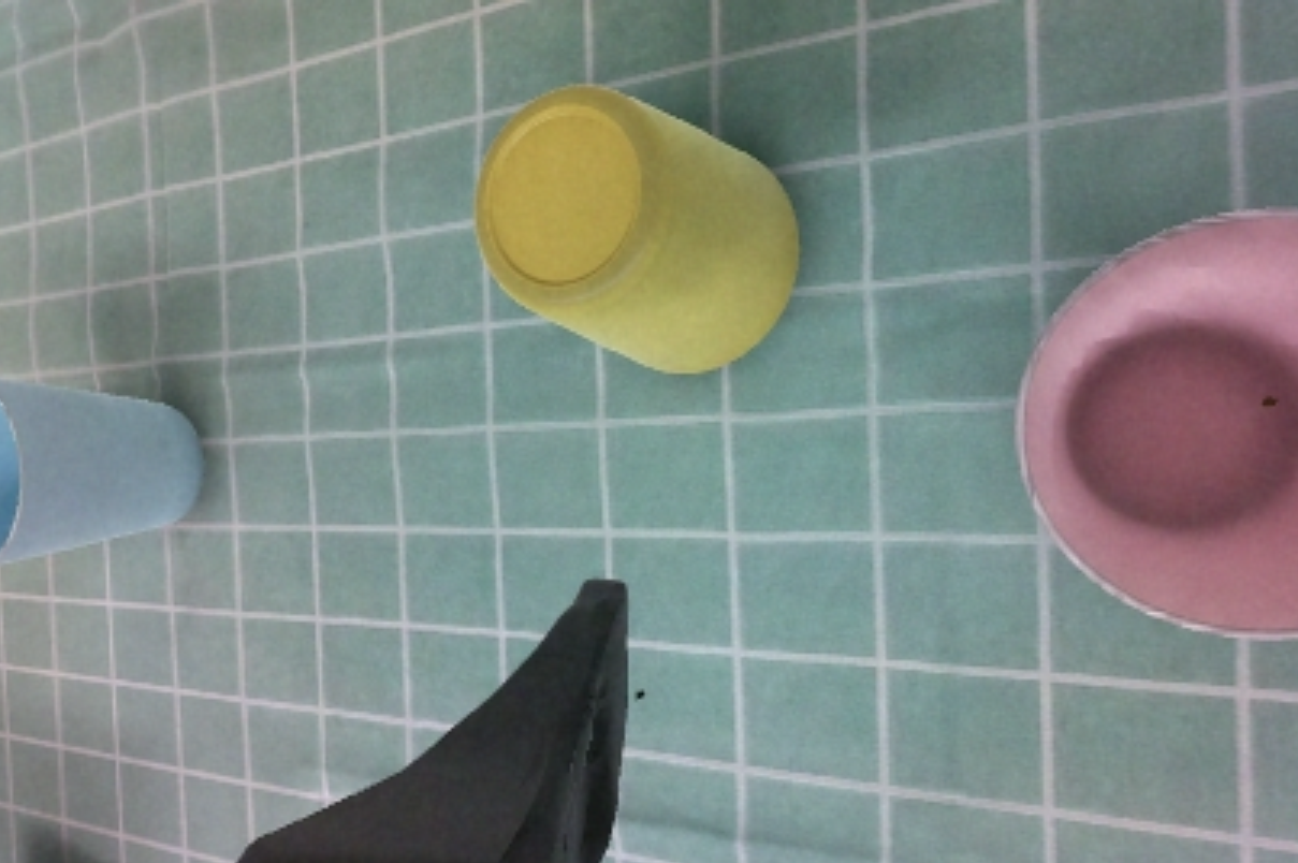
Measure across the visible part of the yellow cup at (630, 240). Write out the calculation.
Actual size ≈ 6.0 cm
Edge pixels: (583, 335), (689, 124)
Size in the image = sqrt((689 - 583)^2 + (335 - 124)^2) = 236 px
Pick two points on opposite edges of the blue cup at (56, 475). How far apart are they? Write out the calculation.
Actual size ≈ 6.5 cm
Edge pixels: (56, 386), (56, 550)
Size in the image = 550 - 386 = 164 px
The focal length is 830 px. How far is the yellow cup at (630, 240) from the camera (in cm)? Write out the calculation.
Distance from the camera = focal length * actual size / size in the image = 830 * 6.0 / 236 = 21.1 cm
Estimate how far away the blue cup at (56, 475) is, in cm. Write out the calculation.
Distance from the camera = focal length * actual size / size in the image = 830 * 6.5 / 164 = 32.9 cm
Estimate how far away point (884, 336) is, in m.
0.25
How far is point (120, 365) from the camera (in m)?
0.40
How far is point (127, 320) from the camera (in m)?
0.40
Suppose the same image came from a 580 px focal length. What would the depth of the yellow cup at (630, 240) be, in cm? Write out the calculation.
Distance from the camera = focal length * actual size / size in the image = 580 * 6.0 / 236 = 14.7 cm
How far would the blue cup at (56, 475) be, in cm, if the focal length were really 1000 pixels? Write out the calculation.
Distance from the camera = focal length * actual size / size in the image = 1000 * 6.5 / 164 = 39.6 cm
